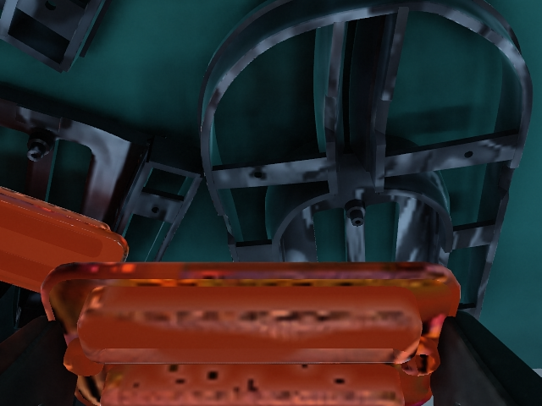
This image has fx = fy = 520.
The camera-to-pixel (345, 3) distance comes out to 129 millimetres.
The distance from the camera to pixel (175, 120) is 178 millimetres.
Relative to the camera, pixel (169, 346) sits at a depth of 80 millimetres.
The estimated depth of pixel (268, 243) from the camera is 184 millimetres.
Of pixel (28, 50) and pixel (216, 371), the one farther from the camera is pixel (28, 50).
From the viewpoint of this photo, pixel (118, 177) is 182 millimetres away.
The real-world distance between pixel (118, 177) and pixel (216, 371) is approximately 106 millimetres.
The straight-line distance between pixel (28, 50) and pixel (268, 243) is 95 millimetres.
